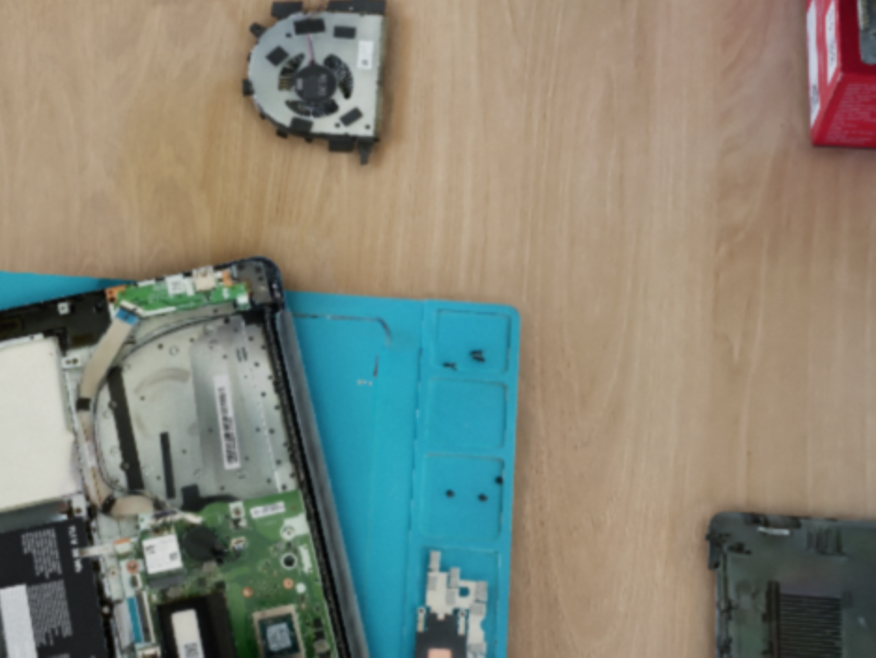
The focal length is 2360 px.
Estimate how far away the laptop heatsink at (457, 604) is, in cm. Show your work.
Actual size ≈ 3.6 cm
Opposite edges: (426, 604), (485, 604)
Size in the image = 485 - 426 = 59 px
Distance from the camera = focal length · actual size / size in the image = 2360 · 3.6 / 59 = 144.0 cm
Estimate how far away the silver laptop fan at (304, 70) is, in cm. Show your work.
Actual size ≈ 9.1 cm
Opposite edges: (248, 67), (384, 76)
Size in the image = √((384 - 248)² + (76 - 67)²) = 136 px
Distance from the camera = focal length · actual size / size in the image = 2360 · 9.1 / 136 = 157.9 cm
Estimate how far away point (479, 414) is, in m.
1.477
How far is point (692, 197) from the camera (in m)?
1.544
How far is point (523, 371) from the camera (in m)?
1.492
